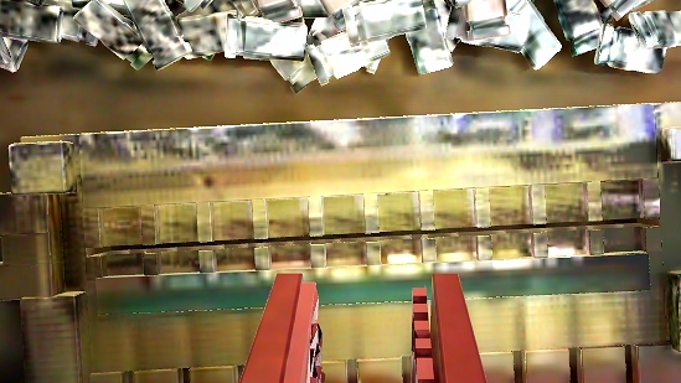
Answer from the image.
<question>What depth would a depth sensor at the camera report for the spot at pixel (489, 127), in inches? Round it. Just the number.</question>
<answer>6</answer>
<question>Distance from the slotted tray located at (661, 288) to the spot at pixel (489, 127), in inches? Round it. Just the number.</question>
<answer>2</answer>
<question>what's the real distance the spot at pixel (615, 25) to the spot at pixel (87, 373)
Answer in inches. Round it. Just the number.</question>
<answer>5</answer>
